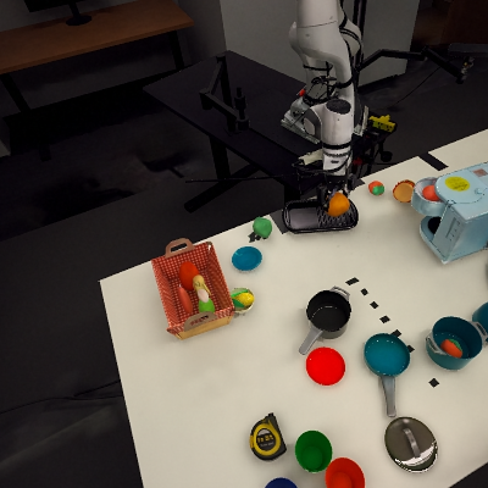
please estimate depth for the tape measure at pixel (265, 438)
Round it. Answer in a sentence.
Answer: The depth at the tape measure at pixel (265, 438) is 82 cm.
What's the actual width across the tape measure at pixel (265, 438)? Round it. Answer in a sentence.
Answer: The real width of the tape measure at pixel (265, 438) is roughly 7 cm.
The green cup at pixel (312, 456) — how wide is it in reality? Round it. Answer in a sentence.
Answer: Edge to edge, the green cup at pixel (312, 456) spans 8 cm.
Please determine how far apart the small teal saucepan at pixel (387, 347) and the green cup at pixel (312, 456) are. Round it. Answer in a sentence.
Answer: The distance of the small teal saucepan at pixel (387, 347) from the green cup at pixel (312, 456) is about 33 cm.
